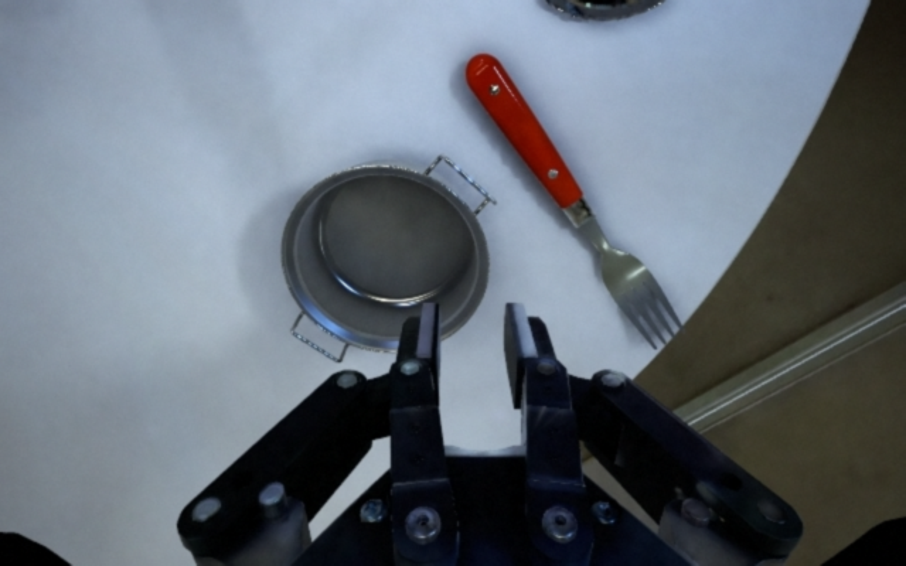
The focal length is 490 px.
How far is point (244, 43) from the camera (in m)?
0.230
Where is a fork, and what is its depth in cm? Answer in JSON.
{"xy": [486, 87], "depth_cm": 22.6}
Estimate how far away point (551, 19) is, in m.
0.225
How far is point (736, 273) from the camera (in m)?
1.111
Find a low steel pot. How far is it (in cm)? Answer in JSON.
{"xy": [351, 231], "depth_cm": 27.3}
